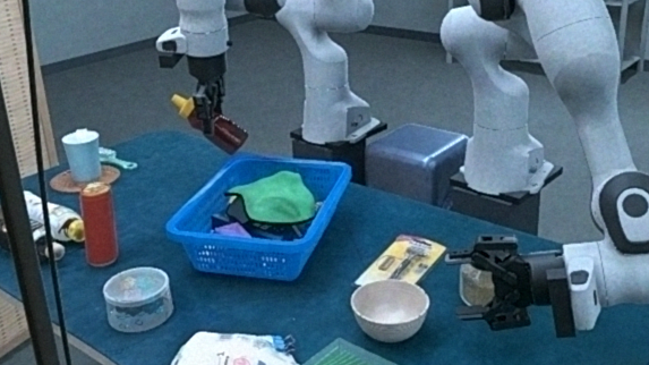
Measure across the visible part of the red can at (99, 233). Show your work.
True size ~ 15.3 cm
Edges: (94, 183), (103, 266)
Size in the image = sqrt((103 - 94)**2 + (266 - 183)**2) = 83 px
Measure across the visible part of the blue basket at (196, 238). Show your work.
True size ~ 27.4 cm
Edges: (183, 207), (328, 223)
Size in the image = sqrt((328 - 183)**2 + (223 - 207)**2) = 146 px
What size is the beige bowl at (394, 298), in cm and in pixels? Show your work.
True size ~ 11.2 cm
Edges: (353, 310), (427, 310)
Size in the image = 427 - 353 = 74 px
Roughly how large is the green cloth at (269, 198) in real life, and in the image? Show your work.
True size ~ 15.4 cm
Edges: (234, 198), (313, 198)
Size in the image = 313 - 234 = 79 px
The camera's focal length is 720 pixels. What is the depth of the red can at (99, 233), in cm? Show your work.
Distance from the camera = focal length * true size / size in the image = 720 * 15.3 / 83 = 132.7 cm
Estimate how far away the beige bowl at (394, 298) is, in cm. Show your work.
Distance from the camera = focal length * true size / size in the image = 720 * 11.2 / 74 = 109.0 cm
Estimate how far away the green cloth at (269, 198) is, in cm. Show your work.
Distance from the camera = focal length * true size / size in the image = 720 * 15.4 / 79 = 140.4 cm
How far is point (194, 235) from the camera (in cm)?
122.9
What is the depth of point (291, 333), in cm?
112.4
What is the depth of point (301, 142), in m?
1.895
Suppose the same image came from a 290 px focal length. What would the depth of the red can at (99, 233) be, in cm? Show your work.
Distance from the camera = focal length * true size / size in the image = 290 * 15.3 / 83 = 53.5 cm
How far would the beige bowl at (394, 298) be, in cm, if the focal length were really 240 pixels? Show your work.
Distance from the camera = focal length * true size / size in the image = 240 * 11.2 / 74 = 36.3 cm
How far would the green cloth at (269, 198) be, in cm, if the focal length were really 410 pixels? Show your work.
Distance from the camera = focal length * true size / size in the image = 410 * 15.4 / 79 = 79.9 cm
